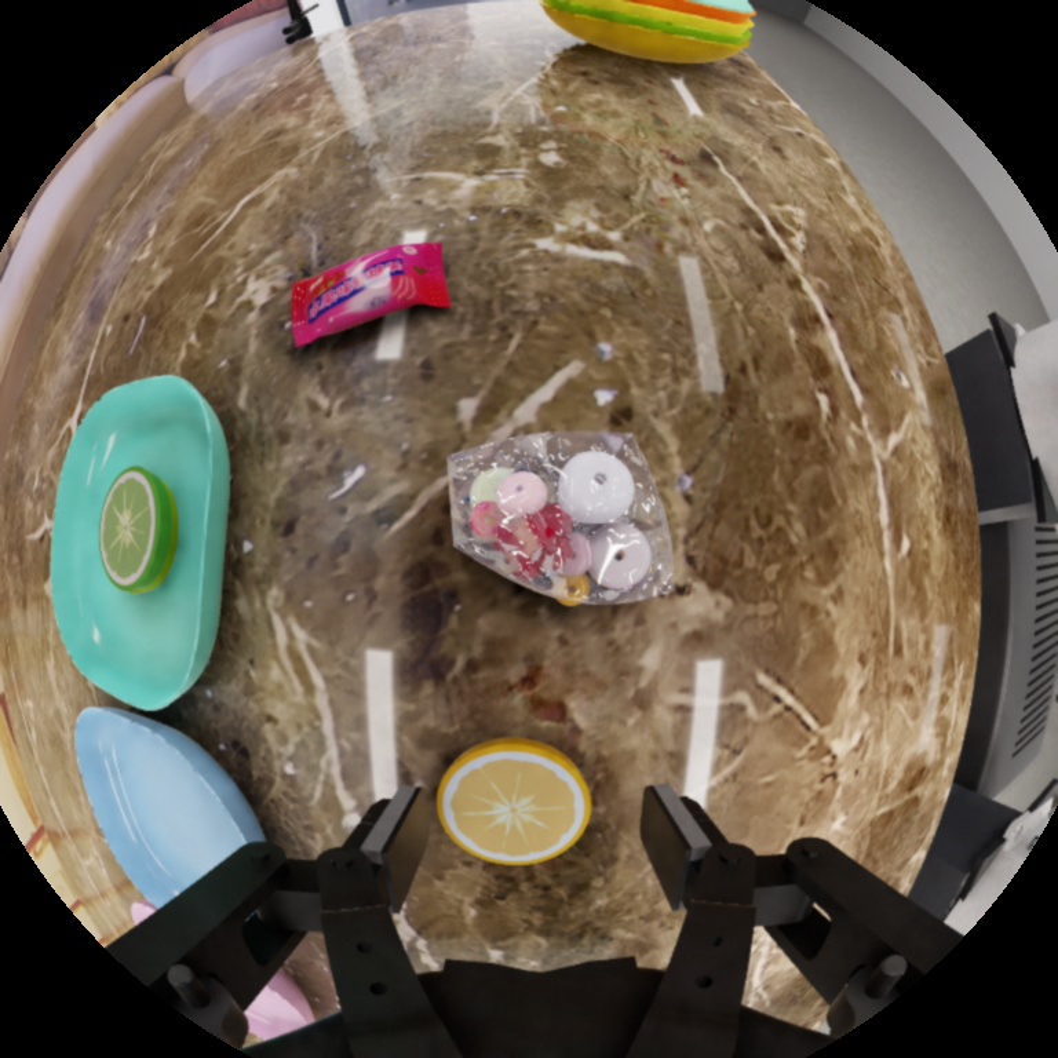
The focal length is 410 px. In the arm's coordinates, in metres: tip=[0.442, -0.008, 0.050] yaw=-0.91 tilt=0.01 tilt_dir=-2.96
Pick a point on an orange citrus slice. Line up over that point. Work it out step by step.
Orange citrus slice: pixel (509, 787)
Where the gripper would land: (534, 805)
Error right in the picture ≈ -0.009 m
Error up in the picture ≈ 0.007 m
Picture right, in the arm's axes = (cos(yaw), sin(yaw)) = (cos(-0.91), sin(-0.91)) = (0.614, -0.790)
Picture up, in the arm's axes = (-sin(yaw), cos(yaw)) = (0.790, 0.614)
Move = error right × picture right + error up × picture up = -0.009 × (0.614, -0.790) + 0.007 × (0.790, 0.614) = (0.000, 0.011) m
New position = tip + move = (0.442, -0.008) + (0.000, 0.011) = (0.442, 0.003) m
Length of the move = √(0.000² + 0.011²) = 0.011 m
Lined up to begin with (within 0.02 m)? 0.011 < 0.02, so yes
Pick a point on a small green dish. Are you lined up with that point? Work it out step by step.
Small green dish: pixel (117, 637)
Where the gripper would land: (534, 805)
Error right in the picture ≈ -0.196 m
Error up in the picture ≈ 0.037 m
Picture right, in the arm's axes = (cos(yaw), sin(yaw)) = (cos(-0.91), sin(-0.91)) = (0.614, -0.790)
Picture up, in the arm's axes = (-sin(yaw), cos(yaw)) = (0.790, 0.614)
Move = error right × picture right + error up × picture up = -0.196 × (0.614, -0.790) + 0.037 × (0.790, 0.614) = (-0.091, 0.178) m
New position = tip + move = (0.442, -0.008) + (-0.091, 0.178) = (0.351, 0.170) m
Length of the move = √((-0.091)² + 0.178²) = 0.200 m
Lined up (within 0.02 m)? 0.200 ≥ 0.02, so no
